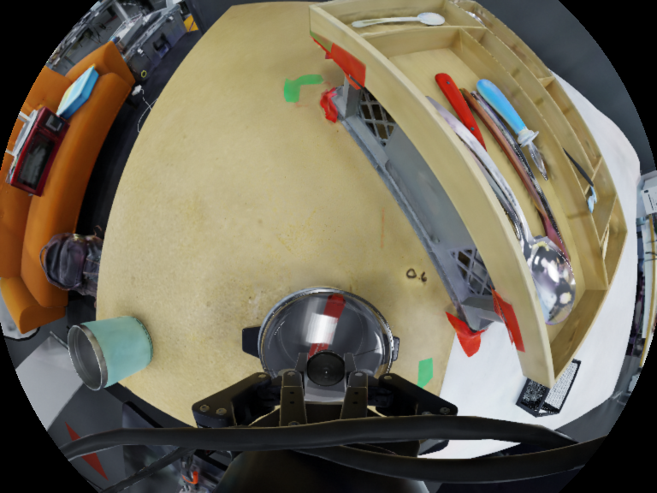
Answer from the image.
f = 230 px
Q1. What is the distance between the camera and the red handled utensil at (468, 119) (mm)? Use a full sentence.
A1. The distance between the lens and the red handled utensil at (468, 119) is 163 mm.

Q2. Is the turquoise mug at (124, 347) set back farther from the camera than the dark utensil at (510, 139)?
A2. Yes

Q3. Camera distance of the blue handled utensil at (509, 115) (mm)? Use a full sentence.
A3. Relative to the camera, the blue handled utensil at (509, 115) sits at a depth of 158 mm.

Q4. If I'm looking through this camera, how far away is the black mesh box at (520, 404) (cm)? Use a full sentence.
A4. The black mesh box at (520, 404) appears at a camera distance of 24.2 cm.

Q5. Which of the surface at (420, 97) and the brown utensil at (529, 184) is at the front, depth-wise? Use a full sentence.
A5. Weighing the surface at (420, 97) against the brown utensil at (529, 184) for camera distance, the nearer is the surface at (420, 97).

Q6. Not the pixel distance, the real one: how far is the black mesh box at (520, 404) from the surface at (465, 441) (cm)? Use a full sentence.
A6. A string stretched from the black mesh box at (520, 404) to the surface at (465, 441) would measure 11.8 cm.

